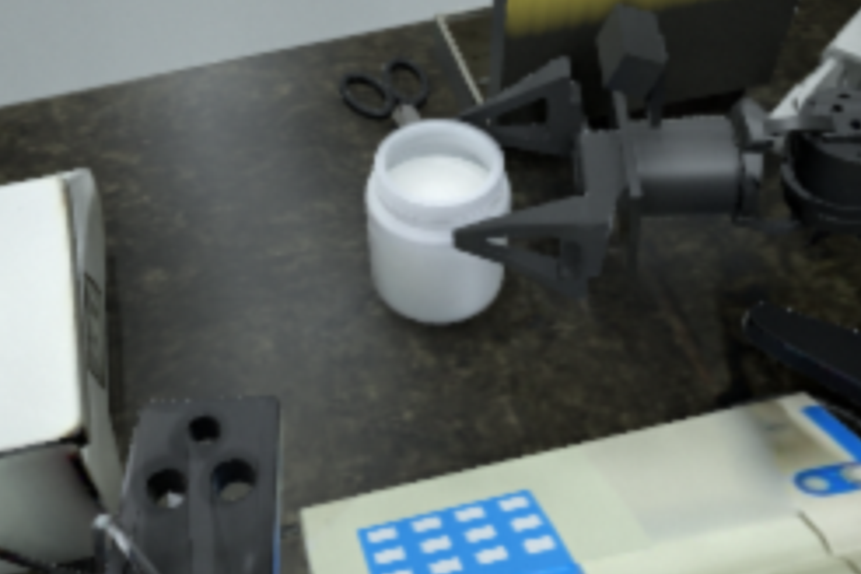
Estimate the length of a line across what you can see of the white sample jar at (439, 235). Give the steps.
Real size ≈ 12.7 cm
Edge pixels: (439, 119), (439, 321)
Apparent size = 321 − 119 = 202 px
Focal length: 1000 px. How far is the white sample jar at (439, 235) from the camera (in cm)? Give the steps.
Depth = focal length × real size ÷ apparent size = 1000 × 12.7 ÷ 202 = 62.9 cm
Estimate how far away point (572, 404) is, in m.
0.594
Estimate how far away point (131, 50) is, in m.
2.373
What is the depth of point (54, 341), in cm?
52.2
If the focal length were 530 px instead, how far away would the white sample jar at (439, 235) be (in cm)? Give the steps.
Depth = focal length × real size ÷ apparent size = 530 × 12.7 ÷ 202 = 33.3 cm
